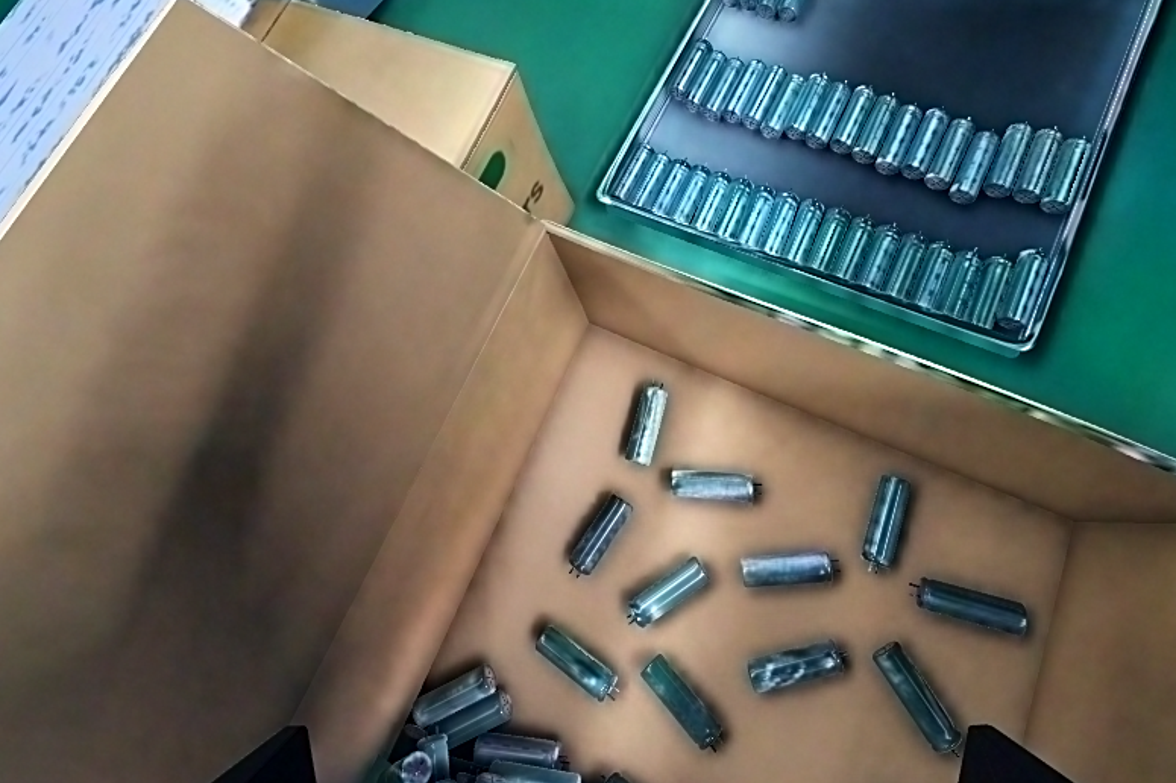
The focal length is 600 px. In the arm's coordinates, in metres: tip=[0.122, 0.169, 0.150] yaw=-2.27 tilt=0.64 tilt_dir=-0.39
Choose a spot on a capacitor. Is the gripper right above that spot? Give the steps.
Capacitor: at (776, 668)
Going straight down, the gripper lands at: (722, 610)
Error right in the image: about 0.024 m
Error up in the image: about -0.022 m
Image right, in the arm's axes = (cos(yaw), sin(yaw)) = (cos(-2.27), sin(-2.27)) = (-0.644, -0.765)
Image up, in the arm's axes = (-sin(yaw), cos(yaw)) = (0.765, -0.644)
Move = error right * image right + error up * image up = 0.024 * (-0.644, -0.765) + (-0.022) * (0.765, -0.644) = (-0.032, -0.004) m
Goal = tip + move = (0.122, 0.169) + (-0.032, -0.004) = (0.090, 0.165) m
Distance to move = sqrt((-0.032)^2 + (-0.004)^2) = 0.032 m
Lined up (within 0.02 m)? 0.032 >= 0.02, so no
